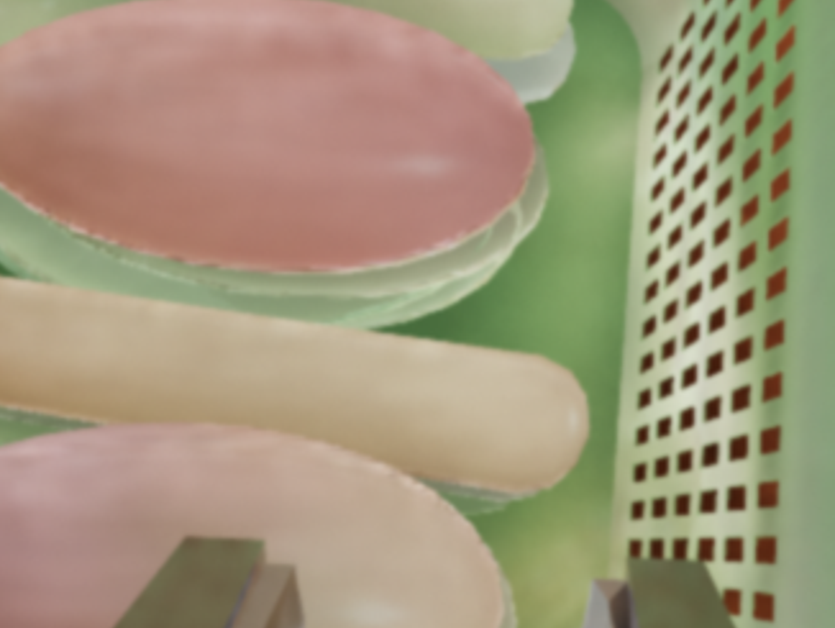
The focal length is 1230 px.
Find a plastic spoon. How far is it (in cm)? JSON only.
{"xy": [324, 114], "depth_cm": 13.0}
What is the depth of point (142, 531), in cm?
11.8
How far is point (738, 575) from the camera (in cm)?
10.8
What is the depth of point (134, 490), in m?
0.116
